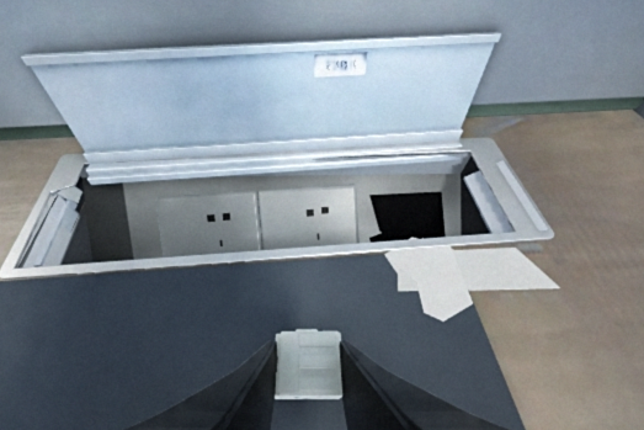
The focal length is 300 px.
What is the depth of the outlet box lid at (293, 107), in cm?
22.5
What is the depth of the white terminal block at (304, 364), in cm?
11.1
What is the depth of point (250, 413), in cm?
6.4
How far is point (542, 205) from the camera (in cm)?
21.5
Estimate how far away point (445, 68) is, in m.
0.211
